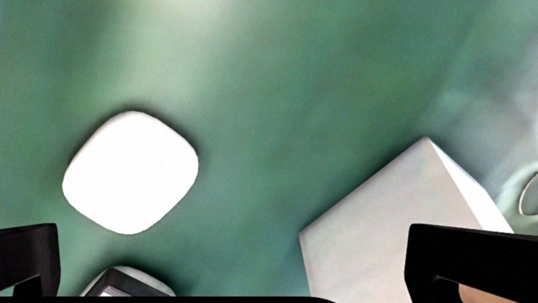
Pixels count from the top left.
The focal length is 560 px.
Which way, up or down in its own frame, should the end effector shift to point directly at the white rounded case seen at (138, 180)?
down
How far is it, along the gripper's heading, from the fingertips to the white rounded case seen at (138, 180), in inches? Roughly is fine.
8
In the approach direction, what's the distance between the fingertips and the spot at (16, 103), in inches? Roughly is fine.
8
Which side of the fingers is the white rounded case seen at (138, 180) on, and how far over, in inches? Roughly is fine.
left by 2
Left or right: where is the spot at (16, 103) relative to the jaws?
left
